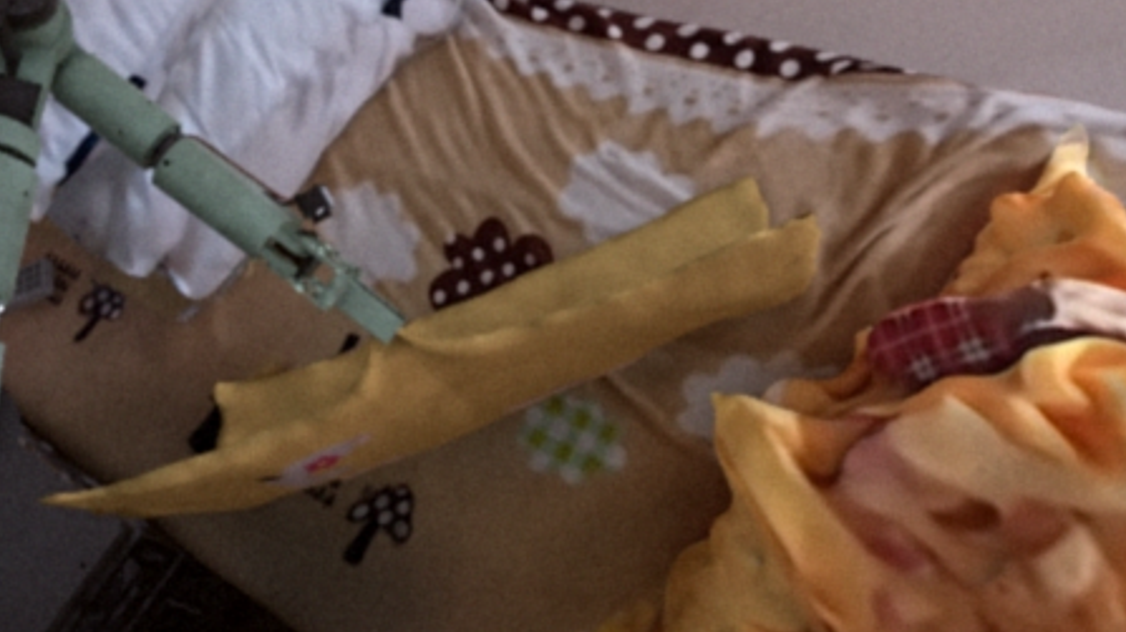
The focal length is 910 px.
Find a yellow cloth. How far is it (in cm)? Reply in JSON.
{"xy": [709, 237], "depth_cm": 104.9}
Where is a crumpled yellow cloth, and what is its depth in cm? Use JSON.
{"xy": [837, 572], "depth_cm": 74.9}
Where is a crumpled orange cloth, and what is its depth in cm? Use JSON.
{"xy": [1066, 200], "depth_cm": 80.6}
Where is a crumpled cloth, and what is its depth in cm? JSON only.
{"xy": [1117, 371], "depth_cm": 65.7}
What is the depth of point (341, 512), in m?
1.066
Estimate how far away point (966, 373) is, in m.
0.720
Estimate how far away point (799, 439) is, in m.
0.767
